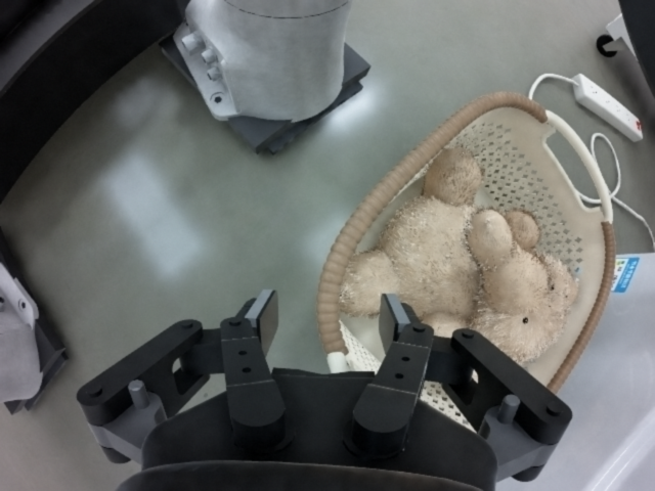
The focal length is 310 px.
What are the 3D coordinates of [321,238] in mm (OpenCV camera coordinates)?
(-6, -7, 333)

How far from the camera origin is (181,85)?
0.318m

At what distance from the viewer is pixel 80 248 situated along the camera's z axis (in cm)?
28.8

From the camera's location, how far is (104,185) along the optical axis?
0.298 metres

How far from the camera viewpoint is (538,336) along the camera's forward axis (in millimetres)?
207

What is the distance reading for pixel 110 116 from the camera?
302mm

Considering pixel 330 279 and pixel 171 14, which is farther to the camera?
pixel 171 14

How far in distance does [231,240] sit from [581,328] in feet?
1.216

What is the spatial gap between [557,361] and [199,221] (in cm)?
39.0

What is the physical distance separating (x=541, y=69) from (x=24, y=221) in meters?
0.872

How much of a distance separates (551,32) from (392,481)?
2.630 feet

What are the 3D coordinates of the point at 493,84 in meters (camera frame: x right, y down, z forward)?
(0.258, -0.250, 0.388)

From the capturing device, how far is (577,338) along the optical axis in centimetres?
21.7

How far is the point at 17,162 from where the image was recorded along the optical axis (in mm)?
215

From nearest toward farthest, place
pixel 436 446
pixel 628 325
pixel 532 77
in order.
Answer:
pixel 436 446
pixel 628 325
pixel 532 77

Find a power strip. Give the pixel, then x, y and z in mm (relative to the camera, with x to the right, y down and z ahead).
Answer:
(593, 95), at (519, -293, 397)

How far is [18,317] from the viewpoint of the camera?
0.230 metres

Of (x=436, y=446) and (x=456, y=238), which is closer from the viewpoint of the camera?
(x=436, y=446)
